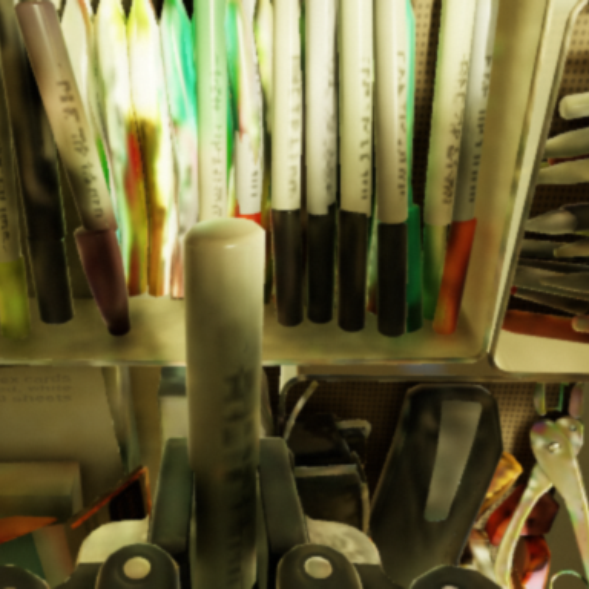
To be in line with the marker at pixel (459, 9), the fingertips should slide 3.2 inches to the right.
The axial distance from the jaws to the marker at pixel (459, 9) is 4.3 inches.
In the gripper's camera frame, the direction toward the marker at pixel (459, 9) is up.
